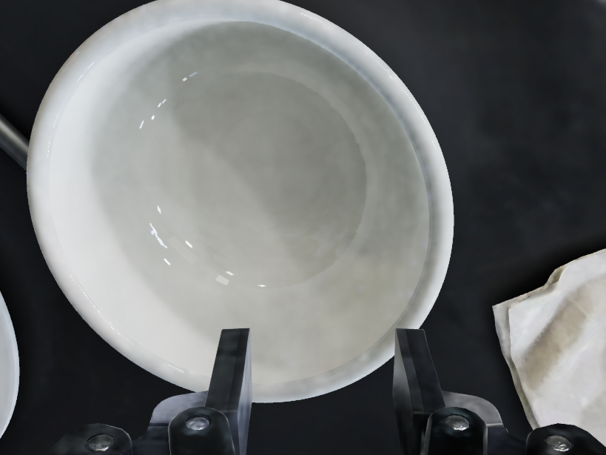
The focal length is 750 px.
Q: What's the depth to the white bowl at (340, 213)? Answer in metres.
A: Roughly 0.276 m
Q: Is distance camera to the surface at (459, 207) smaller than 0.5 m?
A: Yes
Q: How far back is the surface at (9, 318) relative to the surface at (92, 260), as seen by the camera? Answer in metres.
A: Roughly 0.067 m
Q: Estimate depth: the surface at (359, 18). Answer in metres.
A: Roughly 0.258 m
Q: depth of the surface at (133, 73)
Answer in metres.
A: Roughly 0.245 m
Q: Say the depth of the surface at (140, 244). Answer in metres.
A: Roughly 0.275 m
